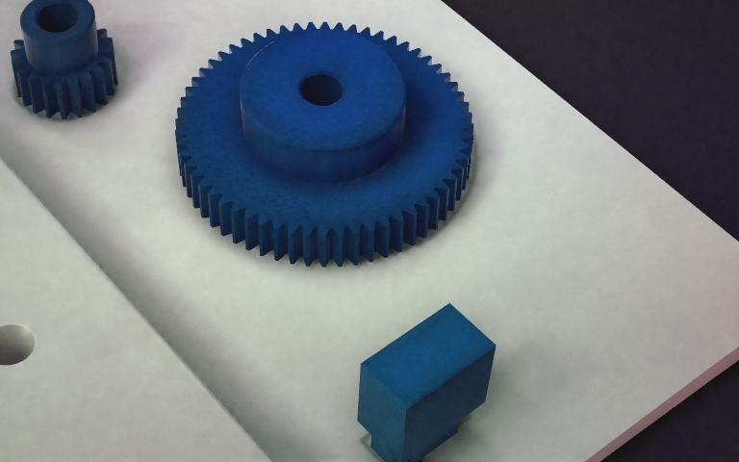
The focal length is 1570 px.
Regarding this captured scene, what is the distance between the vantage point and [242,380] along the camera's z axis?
29.6cm

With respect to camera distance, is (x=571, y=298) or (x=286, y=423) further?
(x=571, y=298)

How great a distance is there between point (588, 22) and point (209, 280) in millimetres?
120

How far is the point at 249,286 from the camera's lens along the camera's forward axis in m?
0.31

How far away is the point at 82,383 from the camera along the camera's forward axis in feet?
0.91

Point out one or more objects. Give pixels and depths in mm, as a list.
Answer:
- blue rectangular plug (404, 383): 265 mm
- small blue gear (54, 66): 330 mm

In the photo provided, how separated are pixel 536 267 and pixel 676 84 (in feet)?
0.23

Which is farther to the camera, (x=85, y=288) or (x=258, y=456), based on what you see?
(x=85, y=288)

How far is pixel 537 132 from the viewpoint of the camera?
1.116 feet

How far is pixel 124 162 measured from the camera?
0.33m

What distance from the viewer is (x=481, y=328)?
0.30 m

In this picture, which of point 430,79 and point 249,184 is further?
point 430,79

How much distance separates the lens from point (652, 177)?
0.33m

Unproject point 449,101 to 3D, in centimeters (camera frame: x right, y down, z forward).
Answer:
(1.7, -2.7, 33.1)

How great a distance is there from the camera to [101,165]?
0.33 metres

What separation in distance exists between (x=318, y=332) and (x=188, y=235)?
0.04 meters

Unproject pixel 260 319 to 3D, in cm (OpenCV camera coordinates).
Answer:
(-2.1, 1.7, 30.5)

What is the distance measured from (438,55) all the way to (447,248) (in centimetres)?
5.7
